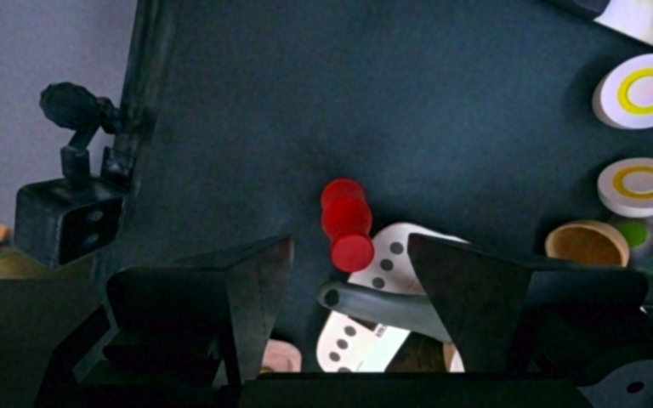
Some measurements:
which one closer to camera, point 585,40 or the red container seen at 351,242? the red container seen at 351,242
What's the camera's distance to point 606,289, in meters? 0.067 m
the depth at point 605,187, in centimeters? 18.5 cm
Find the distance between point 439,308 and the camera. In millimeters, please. 109 mm
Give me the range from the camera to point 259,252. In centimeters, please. 8.8 cm
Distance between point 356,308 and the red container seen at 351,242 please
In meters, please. 0.044 m
